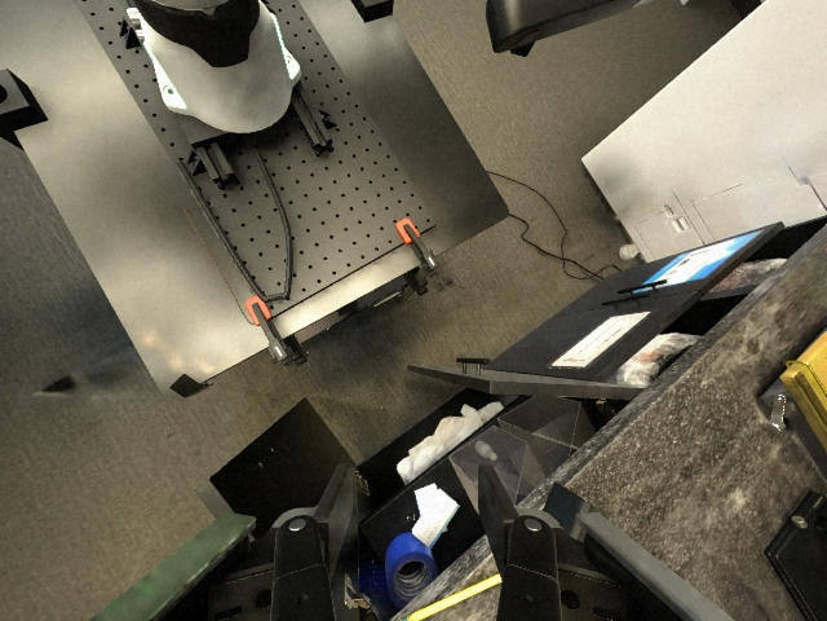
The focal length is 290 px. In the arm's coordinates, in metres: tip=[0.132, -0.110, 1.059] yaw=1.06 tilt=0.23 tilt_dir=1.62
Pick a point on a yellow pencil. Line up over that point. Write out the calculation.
Yellow pencil: pixel (418, 615)
Where the gripper would land: (361, 368)
Offset right in the image ≈ 0.051 m
Offset up in the image ≈ -0.241 m
Image right, in the arm's axes = (cos(yaw), sin(yaw)) = (cos(1.06), sin(1.06)) = (0.489, 0.872)
Image up, in the arm's axes = (-sin(yaw), cos(yaw)) = (-0.872, 0.489)
Move = offset right × image right + offset up × image up = 0.051 × (0.489, 0.872) + (-0.241) × (-0.872, 0.489) = (0.235, -0.073) m
Goal = tip + move = (0.132, -0.110) + (0.235, -0.073) = (0.367, -0.183) m
Length of the move = √(0.235² + (-0.073)²) = 0.246 m
Lined up before moving (within 0.02 m)? 0.246 ≥ 0.02, so no
